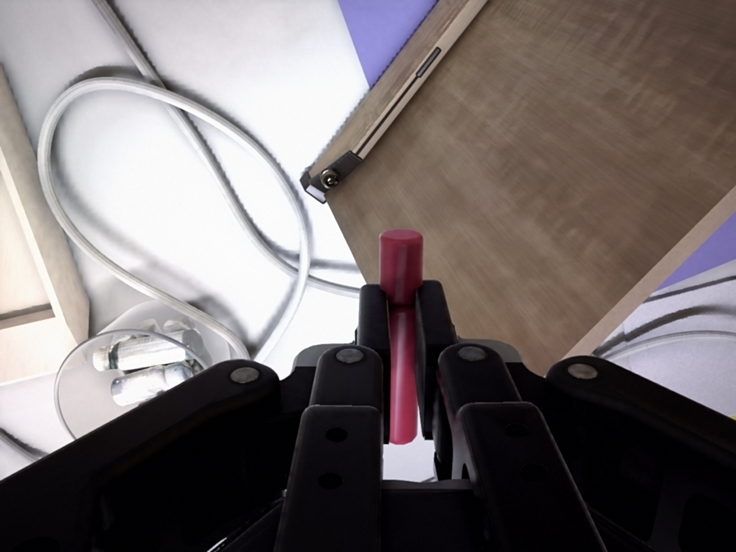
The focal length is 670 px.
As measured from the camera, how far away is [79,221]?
1.598 ft

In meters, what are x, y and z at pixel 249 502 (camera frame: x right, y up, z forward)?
(-0.021, -0.040, 0.118)

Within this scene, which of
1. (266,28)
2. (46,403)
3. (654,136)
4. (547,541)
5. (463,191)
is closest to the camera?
(547,541)

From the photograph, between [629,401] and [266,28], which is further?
[266,28]

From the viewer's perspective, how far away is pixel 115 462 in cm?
9.3

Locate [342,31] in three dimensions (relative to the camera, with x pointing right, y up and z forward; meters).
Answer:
(-0.016, 0.161, 0.439)

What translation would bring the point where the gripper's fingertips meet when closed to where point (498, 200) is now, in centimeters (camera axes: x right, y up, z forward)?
(5.3, 4.6, 14.4)

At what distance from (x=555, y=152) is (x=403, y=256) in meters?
0.170

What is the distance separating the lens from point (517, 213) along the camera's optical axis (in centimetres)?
29.7

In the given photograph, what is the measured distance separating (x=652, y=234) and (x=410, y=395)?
12.4cm

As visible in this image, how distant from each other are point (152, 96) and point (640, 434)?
0.406 m

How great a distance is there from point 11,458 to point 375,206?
1.311 feet

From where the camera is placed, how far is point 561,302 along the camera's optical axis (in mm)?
255

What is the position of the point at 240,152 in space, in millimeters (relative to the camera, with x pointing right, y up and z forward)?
(-90, 87, 468)

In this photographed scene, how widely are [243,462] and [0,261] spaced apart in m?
0.438

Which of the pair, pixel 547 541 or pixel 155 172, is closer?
pixel 547 541

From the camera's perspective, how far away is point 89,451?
0.095 metres

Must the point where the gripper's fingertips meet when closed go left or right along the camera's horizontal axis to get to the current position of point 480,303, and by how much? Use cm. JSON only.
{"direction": "right", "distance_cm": 4.1}

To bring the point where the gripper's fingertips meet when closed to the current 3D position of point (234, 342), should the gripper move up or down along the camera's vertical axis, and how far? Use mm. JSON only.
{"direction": "down", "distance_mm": 39}

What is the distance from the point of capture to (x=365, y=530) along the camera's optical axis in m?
0.075

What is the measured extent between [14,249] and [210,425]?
435 millimetres

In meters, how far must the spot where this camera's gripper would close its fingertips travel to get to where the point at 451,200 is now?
0.183

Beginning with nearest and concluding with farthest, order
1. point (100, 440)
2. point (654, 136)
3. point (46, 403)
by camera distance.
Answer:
point (100, 440) < point (654, 136) < point (46, 403)

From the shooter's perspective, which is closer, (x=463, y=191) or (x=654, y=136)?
(x=654, y=136)

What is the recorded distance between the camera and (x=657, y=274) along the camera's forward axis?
23.3 centimetres

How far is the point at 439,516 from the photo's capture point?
86mm

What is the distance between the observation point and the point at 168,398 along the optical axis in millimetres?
108
